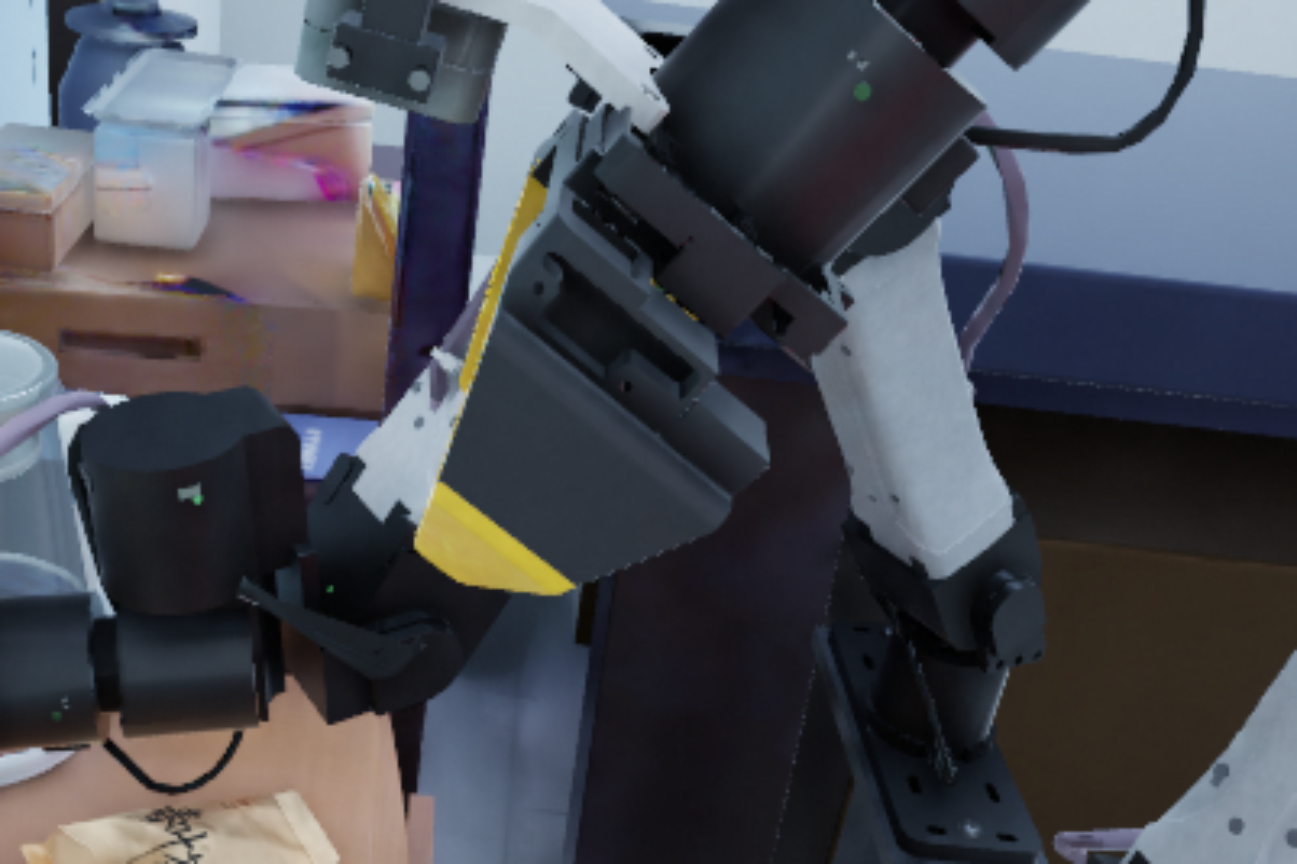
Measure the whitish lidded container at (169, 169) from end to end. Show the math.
Physical size ≈ 6.5 cm
Opposite edges: (94, 184), (210, 184)
Apparent size = 210 − 94 = 116 px
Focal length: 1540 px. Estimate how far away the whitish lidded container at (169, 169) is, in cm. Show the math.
Depth = focal length × physical size / apparent size = 1540 × 6.5 / 116 = 86.3 cm
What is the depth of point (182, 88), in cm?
93.2
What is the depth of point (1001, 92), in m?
1.30
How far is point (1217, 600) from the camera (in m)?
1.09
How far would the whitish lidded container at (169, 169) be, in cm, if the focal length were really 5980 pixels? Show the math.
Depth = focal length × physical size / apparent size = 5980 × 6.5 / 116 = 335.1 cm
